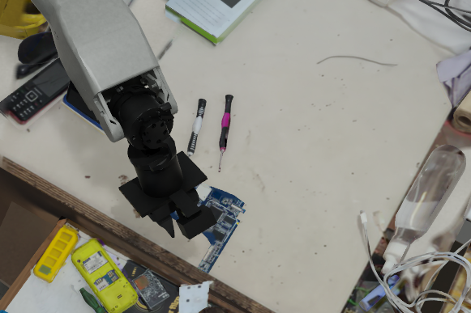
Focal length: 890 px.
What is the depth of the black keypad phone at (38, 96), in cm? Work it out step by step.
Physical size ≈ 5.8 cm
Edge pixels: (27, 81), (48, 109)
Size in pixels = sqrt((48 - 27)^2 + (109 - 81)^2) = 35 px
Depth = focal length * physical size / size in pixels = 890 * 5.8 / 35 = 147.5 cm
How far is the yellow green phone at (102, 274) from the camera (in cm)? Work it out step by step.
Physical size ≈ 11.3 cm
Edge pixels: (82, 246), (126, 308)
Size in pixels = sqrt((126 - 82)^2 + (308 - 246)^2) = 76 px
Depth = focal length * physical size / size in pixels = 890 * 11.3 / 76 = 132.3 cm
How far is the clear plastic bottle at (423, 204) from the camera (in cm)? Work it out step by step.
Physical size ≈ 5.3 cm
Edge pixels: (407, 195), (438, 213)
Size in pixels = sqrt((438 - 407)^2 + (213 - 195)^2) = 36 px
Depth = focal length * physical size / size in pixels = 890 * 5.3 / 36 = 131.0 cm
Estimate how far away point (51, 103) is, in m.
1.39
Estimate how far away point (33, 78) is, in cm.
140.2
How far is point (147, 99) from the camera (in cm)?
109.2
